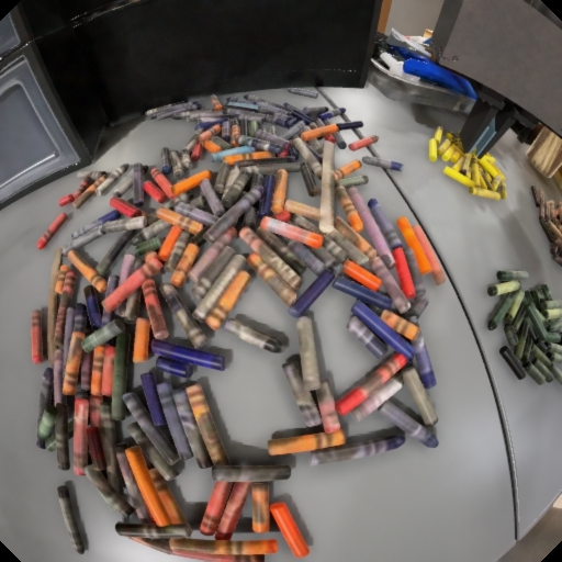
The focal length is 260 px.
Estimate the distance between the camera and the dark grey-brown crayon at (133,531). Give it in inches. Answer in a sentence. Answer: It's about 2.9 inches away.
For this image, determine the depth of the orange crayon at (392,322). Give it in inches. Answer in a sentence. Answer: It's 5.4 inches away.
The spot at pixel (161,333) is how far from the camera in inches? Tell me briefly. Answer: About 5.1 inches from the camera.
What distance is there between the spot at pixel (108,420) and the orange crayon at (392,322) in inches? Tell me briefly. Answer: Straight line: 6.6 inches.
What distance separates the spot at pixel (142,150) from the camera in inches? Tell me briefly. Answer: About 8.3 inches.
